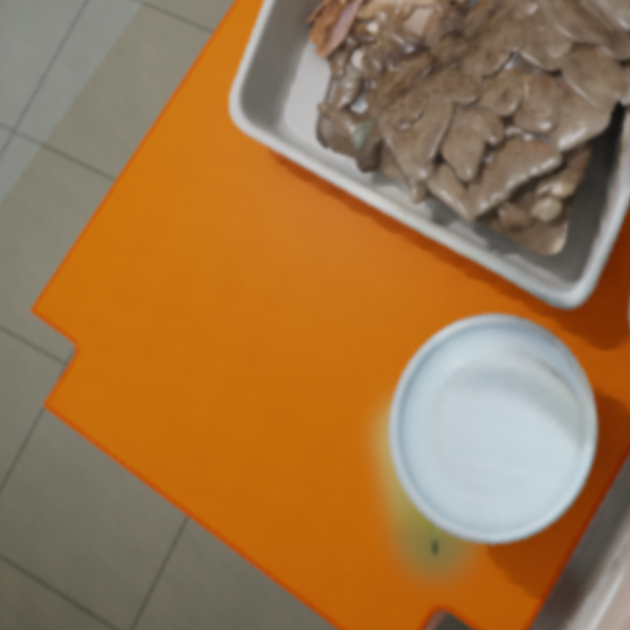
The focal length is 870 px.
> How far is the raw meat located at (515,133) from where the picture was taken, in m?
0.860
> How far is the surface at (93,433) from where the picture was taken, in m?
1.059
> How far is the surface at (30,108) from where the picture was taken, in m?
1.985
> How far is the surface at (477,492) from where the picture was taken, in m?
0.772
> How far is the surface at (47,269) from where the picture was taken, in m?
1.934
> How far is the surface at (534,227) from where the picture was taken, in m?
0.864
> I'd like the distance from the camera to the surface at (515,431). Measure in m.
0.766
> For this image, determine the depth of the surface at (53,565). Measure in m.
1.865
